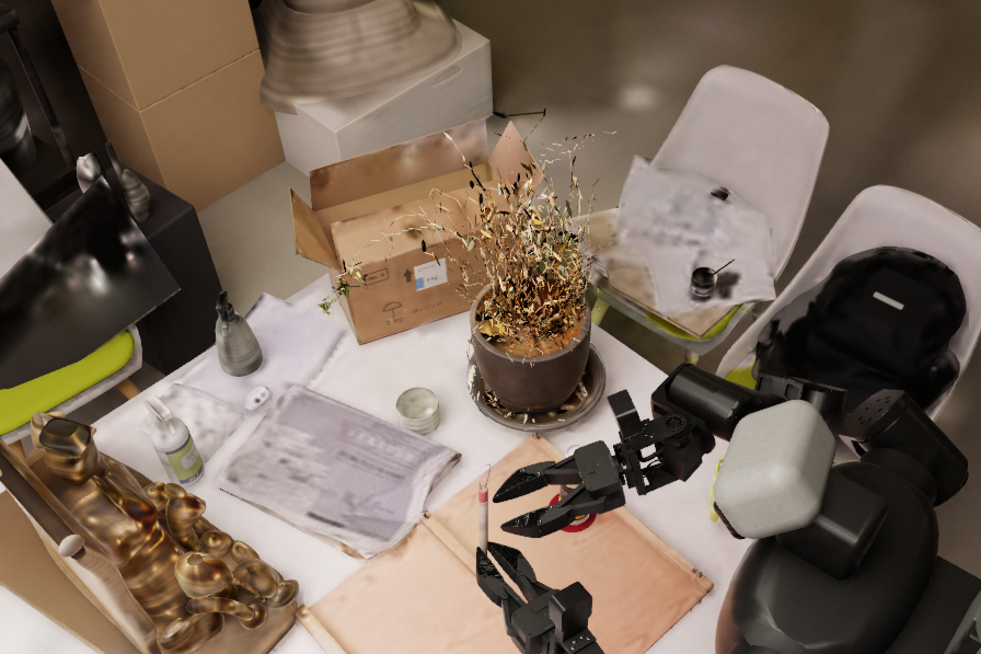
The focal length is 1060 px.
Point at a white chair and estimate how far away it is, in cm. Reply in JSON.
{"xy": [776, 173], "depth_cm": 268.7}
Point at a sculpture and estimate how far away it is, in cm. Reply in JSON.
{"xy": [188, 595], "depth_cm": 171.0}
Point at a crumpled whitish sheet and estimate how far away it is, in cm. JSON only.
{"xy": [670, 204], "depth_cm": 279.9}
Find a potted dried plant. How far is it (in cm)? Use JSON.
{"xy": [542, 358], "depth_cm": 191.5}
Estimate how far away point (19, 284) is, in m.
2.499
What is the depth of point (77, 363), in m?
2.499
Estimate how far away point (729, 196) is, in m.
2.811
